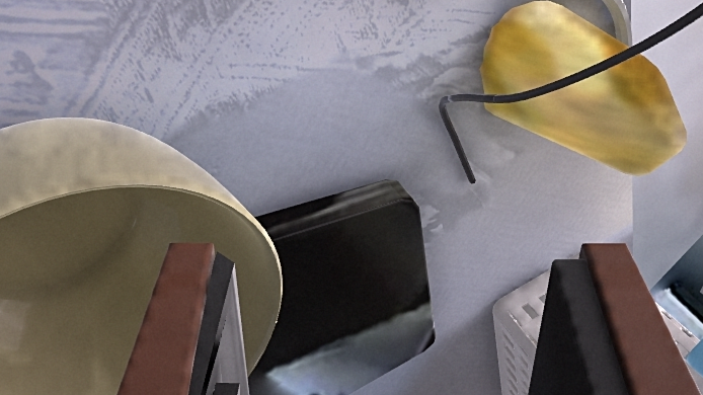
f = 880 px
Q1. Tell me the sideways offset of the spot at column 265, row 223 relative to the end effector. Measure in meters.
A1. left by 0.035 m

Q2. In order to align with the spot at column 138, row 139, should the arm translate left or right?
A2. left

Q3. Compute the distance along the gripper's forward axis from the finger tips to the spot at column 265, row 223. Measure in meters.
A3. 0.192 m

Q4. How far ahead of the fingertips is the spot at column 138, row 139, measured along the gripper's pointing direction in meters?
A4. 0.135 m

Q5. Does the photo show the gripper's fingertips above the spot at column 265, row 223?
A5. no

